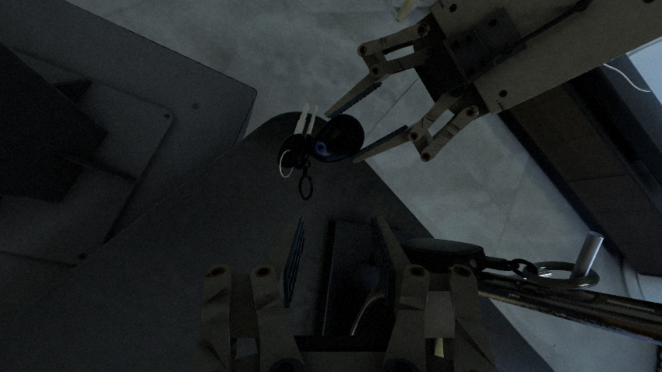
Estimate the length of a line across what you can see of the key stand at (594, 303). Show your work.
Real size ≈ 1.9 cm
Opposite edges: (588, 325), (598, 291)
Size in the image = sqrt((598 - 588)^2 + (325 - 291)^2) = 35 px
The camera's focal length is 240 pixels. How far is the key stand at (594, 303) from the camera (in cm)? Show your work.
Depth = focal length * real size / size in the image = 240 * 1.9 / 35 = 13.0 cm
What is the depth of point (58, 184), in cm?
32.7
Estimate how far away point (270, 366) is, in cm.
6.3
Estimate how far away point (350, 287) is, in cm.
30.3
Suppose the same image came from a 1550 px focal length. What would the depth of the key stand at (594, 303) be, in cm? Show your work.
Depth = focal length * real size / size in the image = 1550 * 1.9 / 35 = 84.1 cm
